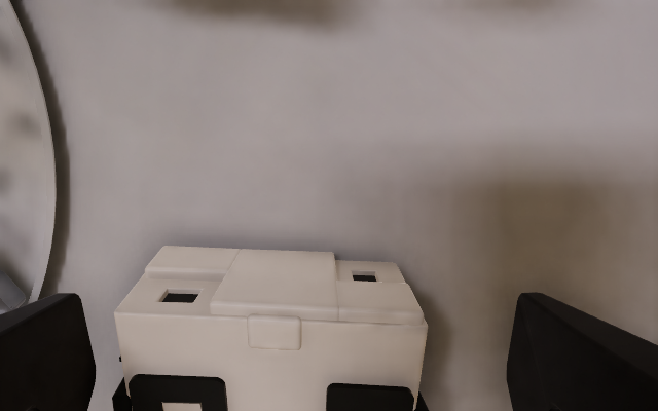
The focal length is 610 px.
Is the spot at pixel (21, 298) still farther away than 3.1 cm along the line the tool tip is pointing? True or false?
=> False.
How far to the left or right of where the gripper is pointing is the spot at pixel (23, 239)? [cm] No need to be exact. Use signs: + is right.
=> -4
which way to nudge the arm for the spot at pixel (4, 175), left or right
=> left
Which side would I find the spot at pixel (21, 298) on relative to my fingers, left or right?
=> left
